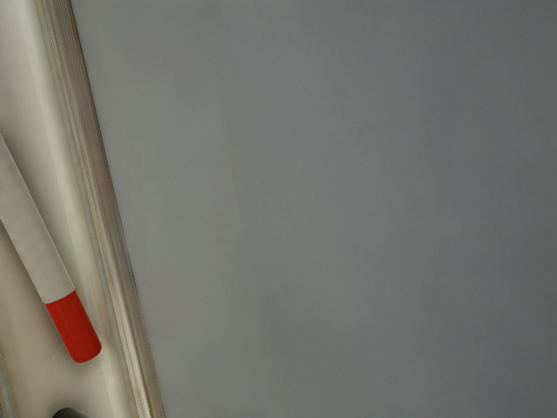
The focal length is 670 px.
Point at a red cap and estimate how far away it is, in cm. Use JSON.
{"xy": [78, 334], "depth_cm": 21.7}
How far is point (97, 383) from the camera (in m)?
0.232
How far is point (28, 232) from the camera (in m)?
0.209
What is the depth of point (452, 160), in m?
0.105
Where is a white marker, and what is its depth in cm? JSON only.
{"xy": [21, 210], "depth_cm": 20.8}
